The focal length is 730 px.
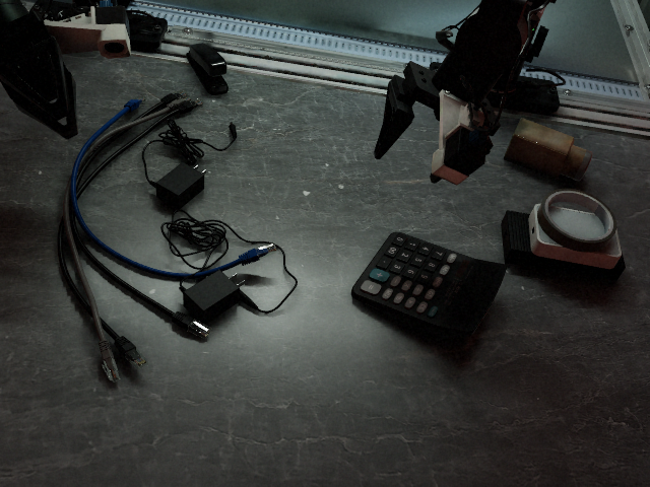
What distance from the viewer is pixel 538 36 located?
3.287 ft

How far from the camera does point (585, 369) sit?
2.607ft

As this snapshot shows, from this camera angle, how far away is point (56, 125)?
756mm

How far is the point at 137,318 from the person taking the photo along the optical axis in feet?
2.508

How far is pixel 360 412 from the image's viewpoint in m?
0.723

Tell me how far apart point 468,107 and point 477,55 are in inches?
3.08

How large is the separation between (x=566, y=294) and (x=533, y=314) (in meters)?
0.057

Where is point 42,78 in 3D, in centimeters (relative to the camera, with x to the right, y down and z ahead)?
(-30.3, -17.7, 77.8)

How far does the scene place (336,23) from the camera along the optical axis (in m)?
1.197

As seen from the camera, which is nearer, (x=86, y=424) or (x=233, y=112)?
(x=86, y=424)

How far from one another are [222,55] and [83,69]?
20.4cm

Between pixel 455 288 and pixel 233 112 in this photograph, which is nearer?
pixel 455 288

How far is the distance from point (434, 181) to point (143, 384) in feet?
1.234

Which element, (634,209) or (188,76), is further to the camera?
(188,76)

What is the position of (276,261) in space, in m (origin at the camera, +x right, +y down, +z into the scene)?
(-0.056, 0.021, 0.842)

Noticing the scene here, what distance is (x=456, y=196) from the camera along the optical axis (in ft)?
3.141

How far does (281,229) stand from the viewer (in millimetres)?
876
